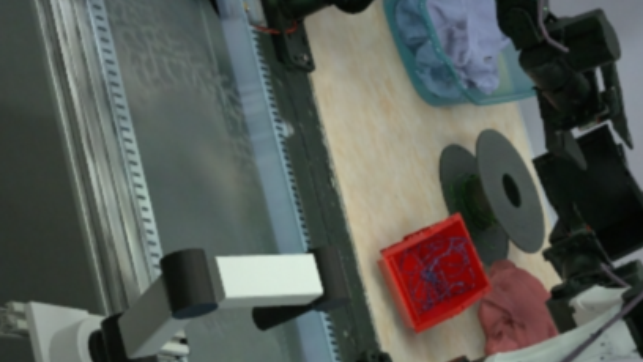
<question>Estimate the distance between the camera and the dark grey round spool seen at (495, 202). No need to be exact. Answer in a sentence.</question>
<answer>Along the camera's viewing axis, the dark grey round spool seen at (495, 202) is 3.6m out.</answer>
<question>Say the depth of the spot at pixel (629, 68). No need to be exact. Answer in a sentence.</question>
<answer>The estimated depth of the spot at pixel (629, 68) from the camera is 3.9m.</answer>
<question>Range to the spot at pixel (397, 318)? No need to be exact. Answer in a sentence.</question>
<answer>From the look of it, the spot at pixel (397, 318) is 3.3m from the camera.</answer>
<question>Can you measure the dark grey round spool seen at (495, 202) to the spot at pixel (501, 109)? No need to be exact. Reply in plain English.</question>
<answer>Straight-line distance, the dark grey round spool seen at (495, 202) to the spot at pixel (501, 109): 0.4m.</answer>
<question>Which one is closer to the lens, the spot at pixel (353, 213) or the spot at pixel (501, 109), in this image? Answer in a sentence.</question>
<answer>Of the two, the spot at pixel (353, 213) and the spot at pixel (501, 109), the one nearest the camera is the spot at pixel (353, 213).</answer>
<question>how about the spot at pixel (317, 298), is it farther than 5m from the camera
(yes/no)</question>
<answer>No</answer>
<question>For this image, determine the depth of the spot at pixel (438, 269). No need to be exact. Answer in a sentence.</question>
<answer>In camera coordinates, the spot at pixel (438, 269) has a depth of 3.4m.</answer>
